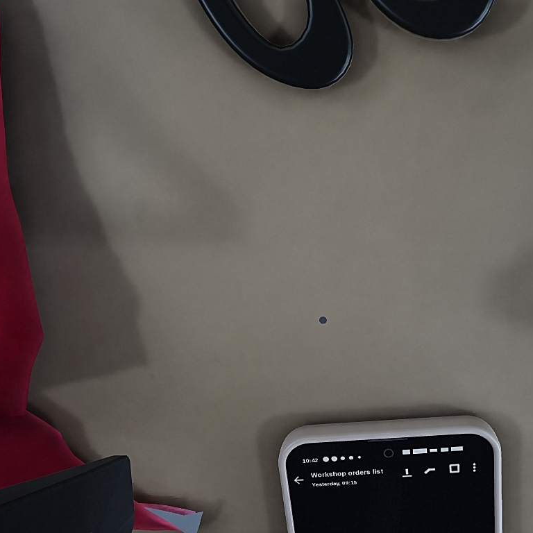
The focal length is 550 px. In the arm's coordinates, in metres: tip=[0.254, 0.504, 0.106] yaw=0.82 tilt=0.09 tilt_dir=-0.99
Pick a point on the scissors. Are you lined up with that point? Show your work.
Scissors: pixel (332, 62)
Where the gripper would land: (367, 308)
Error right in the picture ≈ -0.010 m
Error up in the picture ≈ 0.080 m
Picture right, in the arm's axes = (cos(yaw), sin(yaw)) = (cos(0.82), sin(0.82)) = (0.682, 0.731)
Picture up, in the arm's axes = (-sin(yaw), cos(yaw)) = (-0.731, 0.682)
Move = error right · picture right + error up · picture up = -0.010 · (0.682, 0.731) + 0.080 · (-0.731, 0.682) = (-0.065, 0.047) m
New position = tip + move = (0.254, 0.504) + (-0.065, 0.047) = (0.189, 0.551) m
Distance to move = √((-0.065)² + 0.047²) = 0.080 m
Lined up (within 0.02 m)? 0.080 ≥ 0.02, so no
